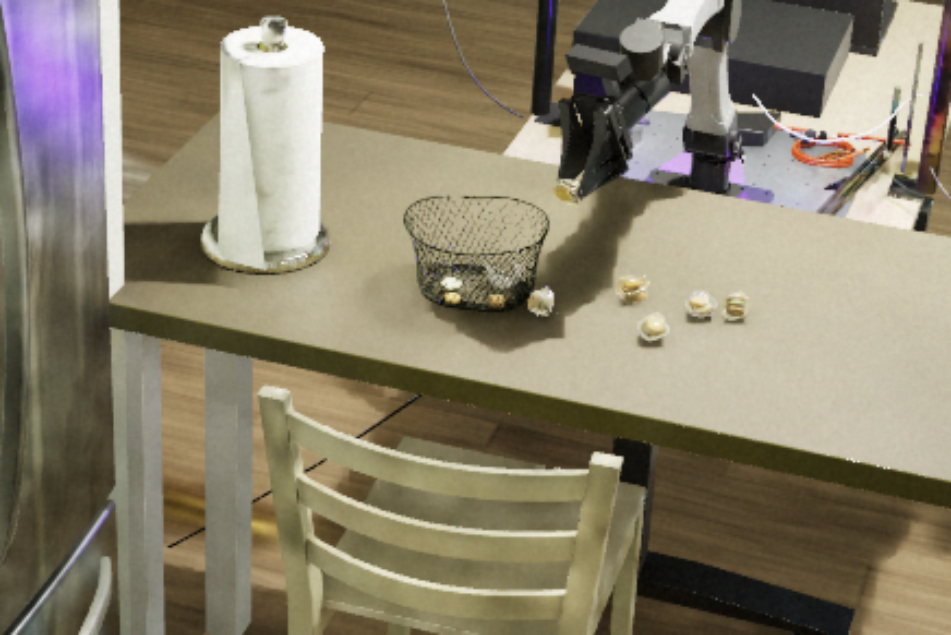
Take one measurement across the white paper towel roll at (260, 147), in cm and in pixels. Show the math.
Real span ≈ 13.8 cm
Edge pixels: (220, 147), (320, 148)
Apparent span = √((320 − 220)² + (148 − 147)²) = 100 px
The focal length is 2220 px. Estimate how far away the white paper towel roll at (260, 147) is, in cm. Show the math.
Depth = focal length × real span ÷ apparent span = 2220 × 13.8 ÷ 100 = 306.4 cm
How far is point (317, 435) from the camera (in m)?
2.700
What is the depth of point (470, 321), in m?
2.974
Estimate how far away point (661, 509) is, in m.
4.176
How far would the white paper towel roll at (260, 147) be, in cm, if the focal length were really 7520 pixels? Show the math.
Depth = focal length × real span ÷ apparent span = 7520 × 13.8 ÷ 100 = 1037.8 cm
